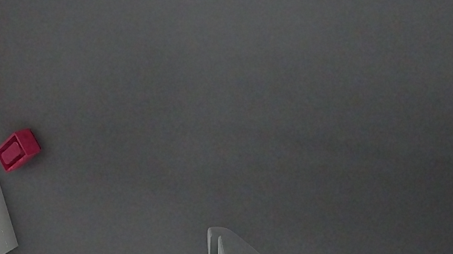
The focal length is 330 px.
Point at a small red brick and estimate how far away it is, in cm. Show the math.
Pixel: (20, 149)
Edge pixels: (8, 138), (26, 161)
Span in the image = √((26 − 8)² + (161 − 138)²) = 29 px
Actual span ≈ 1.8 cm
Depth = focal length × actual span / span in the image = 330 × 1.8 / 29 = 20.5 cm
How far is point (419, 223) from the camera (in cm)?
11.1
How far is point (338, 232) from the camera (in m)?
0.126
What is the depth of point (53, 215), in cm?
22.5
